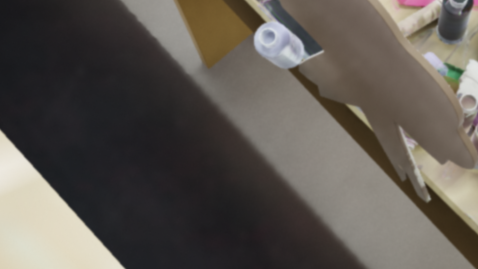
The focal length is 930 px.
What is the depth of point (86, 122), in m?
1.466
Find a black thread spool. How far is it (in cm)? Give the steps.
Pixel: (456, 10)
Edge pixels: (440, 12), (468, 19)
Size in pixels = sqrt((468 - 440)^2 + (19 - 12)^2) = 29 px
Actual size ≈ 2.0 cm
Distance = focal length * actual size / size in pixels = 930 * 2.0 / 29 = 64.1 cm
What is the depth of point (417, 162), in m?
0.657
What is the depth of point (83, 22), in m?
1.513
